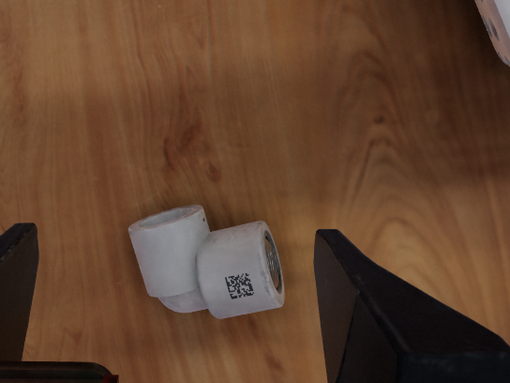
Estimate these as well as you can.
how far in front of the tool tip is the white pipe fitting, along the approach
A) 2.5 in B) 1.2 in C) 1.7 in D) 0.8 in
=> A) 2.5 in
